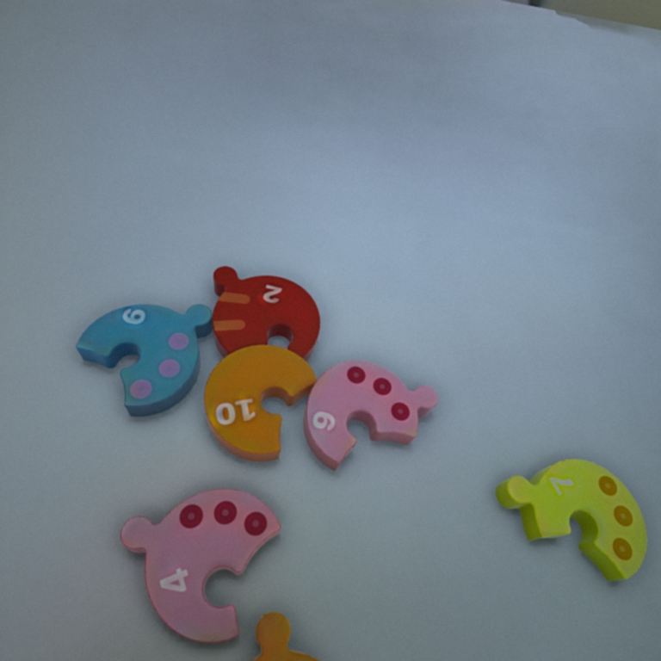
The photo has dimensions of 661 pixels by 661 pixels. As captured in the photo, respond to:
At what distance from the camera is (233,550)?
183mm

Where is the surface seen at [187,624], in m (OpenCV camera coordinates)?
(-0.049, 0.100, 0.169)

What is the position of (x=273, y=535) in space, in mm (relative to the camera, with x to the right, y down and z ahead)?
(-22, 80, 193)

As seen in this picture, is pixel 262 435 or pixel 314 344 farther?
pixel 314 344

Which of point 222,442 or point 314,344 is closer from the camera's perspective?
point 222,442

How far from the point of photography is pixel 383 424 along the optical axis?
217mm

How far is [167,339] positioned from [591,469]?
0.648 ft

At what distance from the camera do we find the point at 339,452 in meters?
0.208

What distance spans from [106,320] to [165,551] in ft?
0.333

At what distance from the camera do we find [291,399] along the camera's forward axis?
21.9 centimetres

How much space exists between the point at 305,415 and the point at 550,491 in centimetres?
11.0

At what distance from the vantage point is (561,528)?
0.207 m

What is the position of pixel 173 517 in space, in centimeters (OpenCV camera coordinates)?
(-5.8, 7.0, 18.5)

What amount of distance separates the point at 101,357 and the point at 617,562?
0.232 metres

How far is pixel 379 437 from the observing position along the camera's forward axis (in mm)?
221

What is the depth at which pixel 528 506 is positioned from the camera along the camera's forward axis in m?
0.213

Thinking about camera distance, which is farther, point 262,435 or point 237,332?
point 237,332

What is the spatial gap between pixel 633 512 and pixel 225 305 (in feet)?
0.665

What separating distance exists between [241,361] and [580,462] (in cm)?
15.8

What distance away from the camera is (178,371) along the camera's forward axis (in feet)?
0.702

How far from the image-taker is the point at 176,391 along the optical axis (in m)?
0.209
